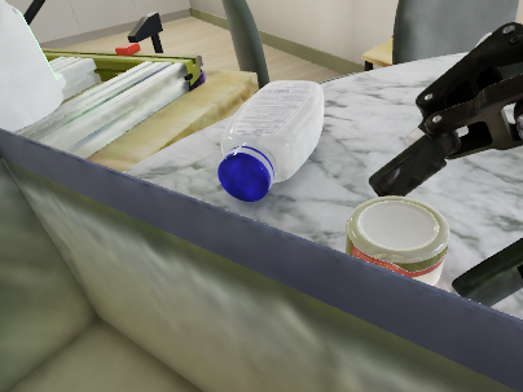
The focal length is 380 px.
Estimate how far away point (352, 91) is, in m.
0.415
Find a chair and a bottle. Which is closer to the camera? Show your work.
Chair: pixel (237, 3), depth ~ 70.3 cm
Bottle: pixel (297, 106), depth ~ 30.1 cm
Comparison: 30.1 < 70.3
Closer: bottle
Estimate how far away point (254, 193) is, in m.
0.273
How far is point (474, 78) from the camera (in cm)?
20.0
